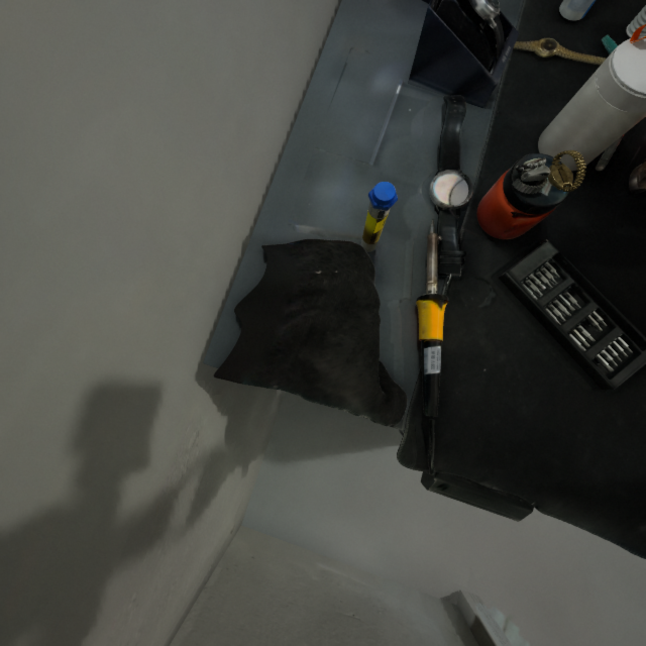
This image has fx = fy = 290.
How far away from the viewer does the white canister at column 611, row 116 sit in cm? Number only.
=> 27.8
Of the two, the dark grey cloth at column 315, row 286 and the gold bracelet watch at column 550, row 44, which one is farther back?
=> gold bracelet watch
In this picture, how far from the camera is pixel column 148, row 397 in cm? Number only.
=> 25.4
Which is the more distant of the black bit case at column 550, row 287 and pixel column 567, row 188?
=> black bit case at column 550, row 287
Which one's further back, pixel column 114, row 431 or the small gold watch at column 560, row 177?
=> small gold watch at column 560, row 177
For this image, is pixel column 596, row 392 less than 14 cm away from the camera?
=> no
